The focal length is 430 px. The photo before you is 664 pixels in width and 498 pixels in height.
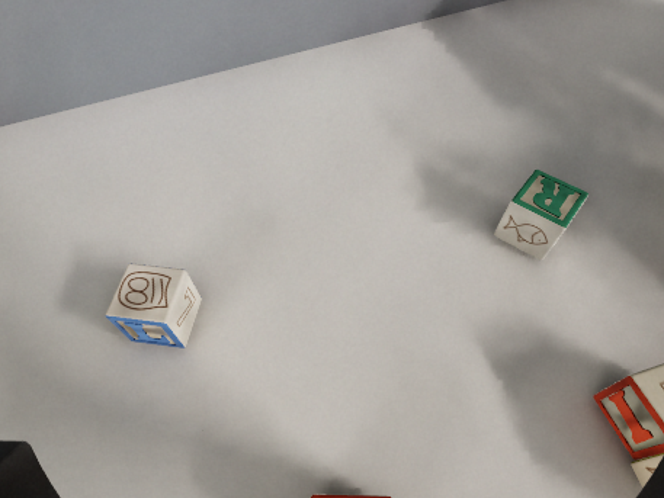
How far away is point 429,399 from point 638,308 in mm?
124

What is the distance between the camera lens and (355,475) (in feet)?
0.587

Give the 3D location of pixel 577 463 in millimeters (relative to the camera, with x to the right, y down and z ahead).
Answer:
(107, 94, 182)

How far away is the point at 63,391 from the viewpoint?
201 mm

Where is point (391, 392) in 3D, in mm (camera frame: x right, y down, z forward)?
(28, 69, 200)

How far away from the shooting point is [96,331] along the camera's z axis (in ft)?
0.721

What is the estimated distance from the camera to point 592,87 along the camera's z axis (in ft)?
1.099

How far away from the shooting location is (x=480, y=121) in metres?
0.314

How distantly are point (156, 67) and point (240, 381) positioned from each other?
0.251m

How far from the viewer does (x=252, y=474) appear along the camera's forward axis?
0.588ft

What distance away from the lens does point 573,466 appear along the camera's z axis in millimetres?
181

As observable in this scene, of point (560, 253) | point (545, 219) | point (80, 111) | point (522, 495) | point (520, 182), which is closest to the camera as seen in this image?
point (522, 495)

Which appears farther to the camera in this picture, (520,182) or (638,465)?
(520,182)

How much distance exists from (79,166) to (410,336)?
0.246 metres

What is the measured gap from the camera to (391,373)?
20.6cm

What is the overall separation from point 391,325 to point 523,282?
0.257 ft

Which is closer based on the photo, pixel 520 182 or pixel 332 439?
pixel 332 439
